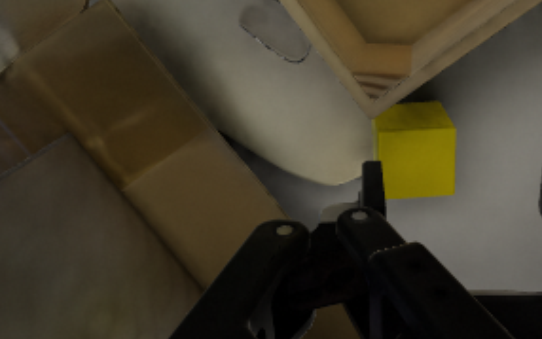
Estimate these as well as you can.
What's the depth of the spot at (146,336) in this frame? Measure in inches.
Approx. 6.9 inches.
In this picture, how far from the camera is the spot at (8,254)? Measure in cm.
Approx. 15.4 centimeters.
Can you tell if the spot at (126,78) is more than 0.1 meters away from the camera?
Yep.
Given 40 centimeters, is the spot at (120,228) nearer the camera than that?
Yep.
